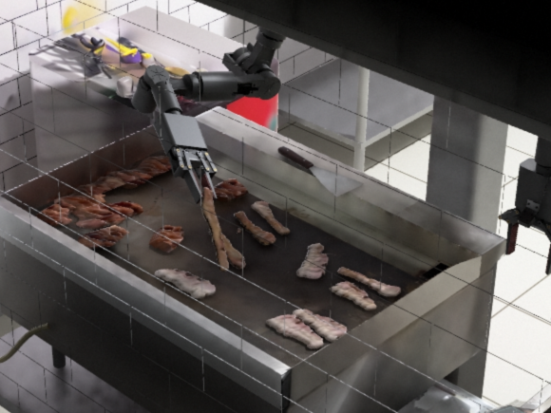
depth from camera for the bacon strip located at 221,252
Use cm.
301 cm
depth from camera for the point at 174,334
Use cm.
282 cm
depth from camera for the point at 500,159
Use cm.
343 cm
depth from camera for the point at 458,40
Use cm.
195 cm
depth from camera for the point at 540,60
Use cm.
187 cm
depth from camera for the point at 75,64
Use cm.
425 cm
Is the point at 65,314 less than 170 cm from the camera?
no
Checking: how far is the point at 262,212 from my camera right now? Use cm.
324 cm
